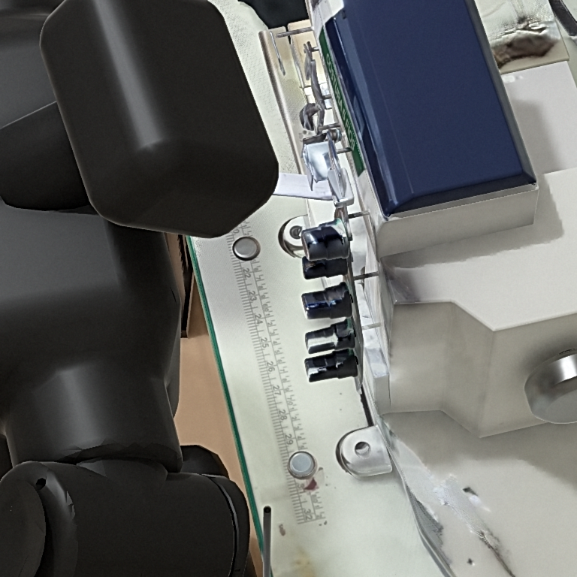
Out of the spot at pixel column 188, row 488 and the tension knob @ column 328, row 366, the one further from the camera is the tension knob @ column 328, row 366.
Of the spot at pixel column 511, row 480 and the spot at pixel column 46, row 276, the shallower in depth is the spot at pixel column 46, row 276.
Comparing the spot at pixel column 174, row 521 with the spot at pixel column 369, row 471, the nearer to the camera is the spot at pixel column 174, row 521.
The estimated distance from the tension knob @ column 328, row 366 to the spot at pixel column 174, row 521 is 55 cm.
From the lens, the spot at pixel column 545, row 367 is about 168 cm away.
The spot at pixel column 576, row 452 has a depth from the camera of 182 cm.
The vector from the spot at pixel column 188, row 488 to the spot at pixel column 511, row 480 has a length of 67 cm.
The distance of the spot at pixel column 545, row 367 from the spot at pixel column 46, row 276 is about 60 cm.
